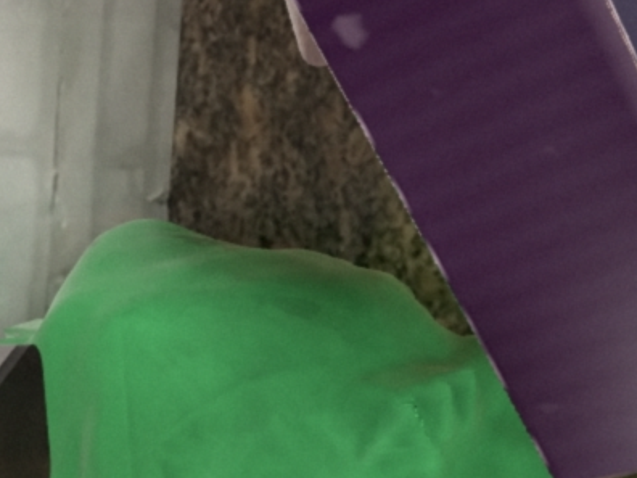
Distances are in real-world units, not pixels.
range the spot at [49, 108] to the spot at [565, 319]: 21.0 inches
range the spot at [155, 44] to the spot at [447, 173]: 23.7 inches
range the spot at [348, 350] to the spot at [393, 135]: 14.0 inches
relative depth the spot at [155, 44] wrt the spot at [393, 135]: 22.7 inches
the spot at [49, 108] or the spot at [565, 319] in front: the spot at [565, 319]
